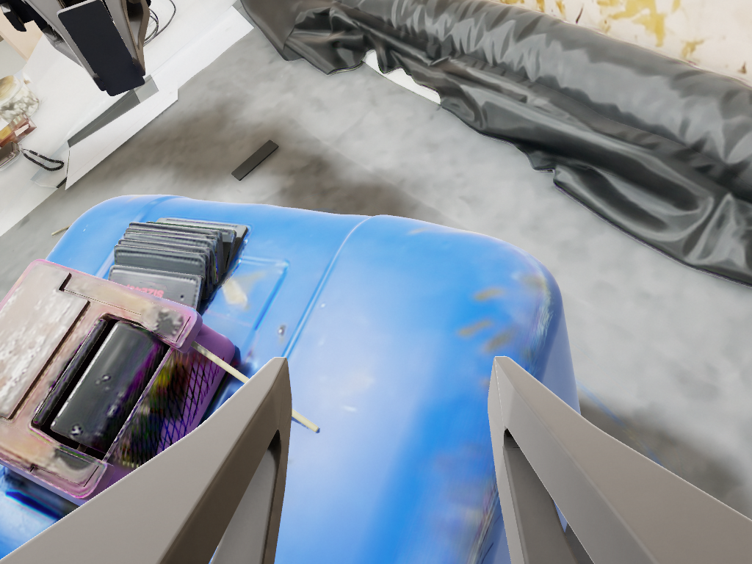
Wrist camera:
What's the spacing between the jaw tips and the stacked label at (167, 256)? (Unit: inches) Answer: About 8.4 in.
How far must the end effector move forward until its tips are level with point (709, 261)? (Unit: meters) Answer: About 0.298 m.
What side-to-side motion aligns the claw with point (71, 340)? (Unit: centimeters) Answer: Left 13.0 cm.
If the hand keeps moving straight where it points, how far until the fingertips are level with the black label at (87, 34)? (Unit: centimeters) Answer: About 24.1 cm.
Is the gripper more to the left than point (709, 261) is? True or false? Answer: True.
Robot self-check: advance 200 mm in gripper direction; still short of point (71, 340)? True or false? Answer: False.
